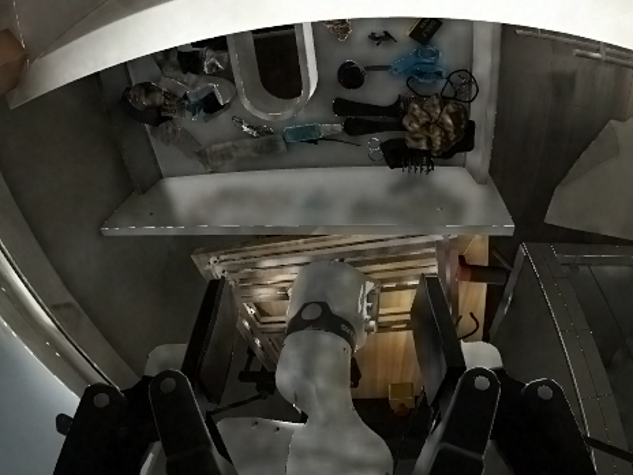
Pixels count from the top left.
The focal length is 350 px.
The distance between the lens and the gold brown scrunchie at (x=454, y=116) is 0.501 metres.
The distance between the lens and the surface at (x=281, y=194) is 0.599 metres.
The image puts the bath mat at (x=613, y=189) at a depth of 1.120 metres.
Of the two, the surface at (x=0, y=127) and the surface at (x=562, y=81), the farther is the surface at (x=562, y=81).
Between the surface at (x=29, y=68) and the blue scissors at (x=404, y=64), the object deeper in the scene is the blue scissors at (x=404, y=64).
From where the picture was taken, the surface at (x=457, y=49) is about 0.477 metres away.
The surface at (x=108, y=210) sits 0.632 metres from the camera.
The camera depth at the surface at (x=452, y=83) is 0.513 metres.
